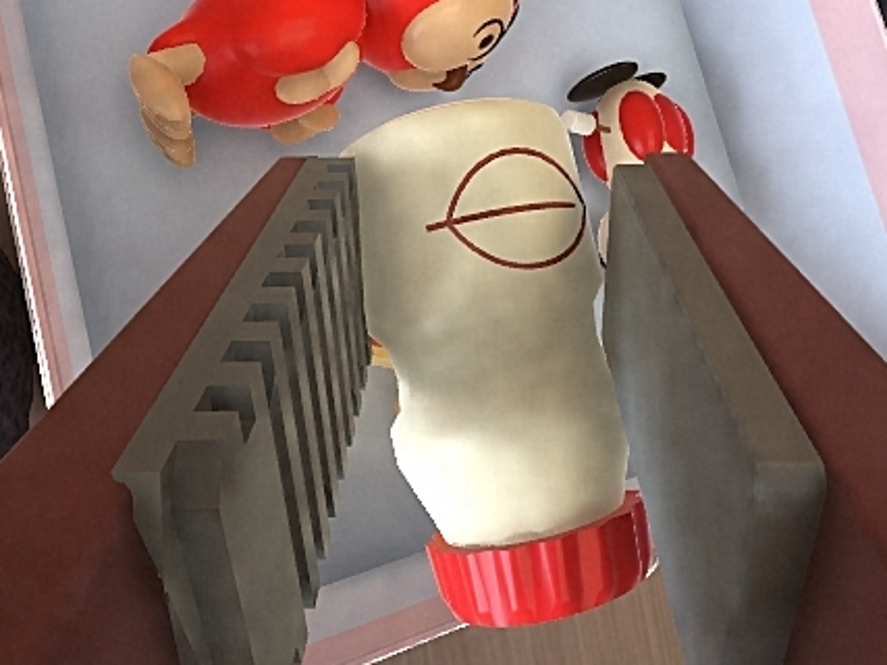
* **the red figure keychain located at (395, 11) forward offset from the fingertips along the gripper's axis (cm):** 11.6
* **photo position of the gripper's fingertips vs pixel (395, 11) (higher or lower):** lower
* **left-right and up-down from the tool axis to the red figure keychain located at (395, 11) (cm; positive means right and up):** -1.9, 0.5
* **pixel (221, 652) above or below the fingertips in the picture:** below
